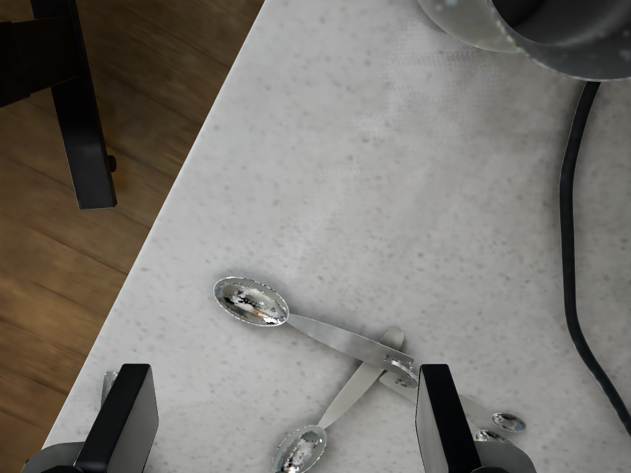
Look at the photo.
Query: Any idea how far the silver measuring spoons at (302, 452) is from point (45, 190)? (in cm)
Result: I get 111cm.
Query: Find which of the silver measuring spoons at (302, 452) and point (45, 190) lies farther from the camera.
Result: point (45, 190)
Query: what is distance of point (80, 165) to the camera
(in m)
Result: I'd estimate 1.24m.
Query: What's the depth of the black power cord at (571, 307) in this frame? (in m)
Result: That's 0.34m.
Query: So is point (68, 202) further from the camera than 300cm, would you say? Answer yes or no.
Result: No.
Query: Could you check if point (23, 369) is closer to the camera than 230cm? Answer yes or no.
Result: Yes.
